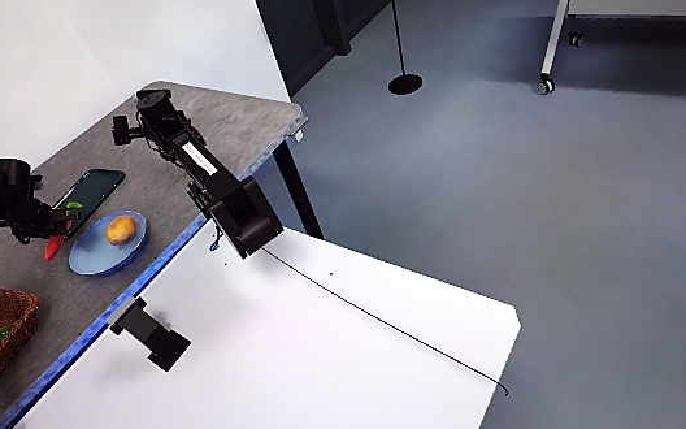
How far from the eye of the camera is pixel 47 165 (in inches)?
56.45

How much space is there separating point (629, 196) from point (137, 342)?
5.866 feet

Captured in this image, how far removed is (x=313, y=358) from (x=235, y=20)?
1.687 m

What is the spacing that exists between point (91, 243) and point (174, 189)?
9.59 inches

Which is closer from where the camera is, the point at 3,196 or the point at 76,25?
the point at 3,196

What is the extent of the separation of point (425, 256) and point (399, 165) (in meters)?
0.578

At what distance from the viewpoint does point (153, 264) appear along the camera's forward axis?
1.006 meters

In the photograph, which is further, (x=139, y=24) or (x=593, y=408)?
(x=139, y=24)

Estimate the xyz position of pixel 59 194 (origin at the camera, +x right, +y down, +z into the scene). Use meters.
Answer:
(-0.844, -0.058, 1.297)

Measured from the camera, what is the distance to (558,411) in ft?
4.251

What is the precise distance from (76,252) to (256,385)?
25.11 inches

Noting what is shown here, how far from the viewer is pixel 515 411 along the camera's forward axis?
131.9 cm

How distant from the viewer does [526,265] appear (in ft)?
5.413

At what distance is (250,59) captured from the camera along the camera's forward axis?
2.079 meters

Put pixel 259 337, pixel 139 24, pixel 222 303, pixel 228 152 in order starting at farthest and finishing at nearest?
pixel 139 24, pixel 228 152, pixel 222 303, pixel 259 337

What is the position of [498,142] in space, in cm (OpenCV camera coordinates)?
(73.1, -33.8, 214.4)

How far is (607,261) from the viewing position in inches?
62.62

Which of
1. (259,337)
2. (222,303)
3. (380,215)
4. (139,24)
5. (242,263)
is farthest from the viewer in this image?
(380,215)

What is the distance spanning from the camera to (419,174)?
2112 millimetres

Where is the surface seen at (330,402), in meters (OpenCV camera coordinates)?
(-0.020, 0.289, 0.676)

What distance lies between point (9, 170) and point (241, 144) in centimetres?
55.6

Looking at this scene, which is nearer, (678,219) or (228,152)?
(228,152)

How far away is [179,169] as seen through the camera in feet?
4.067
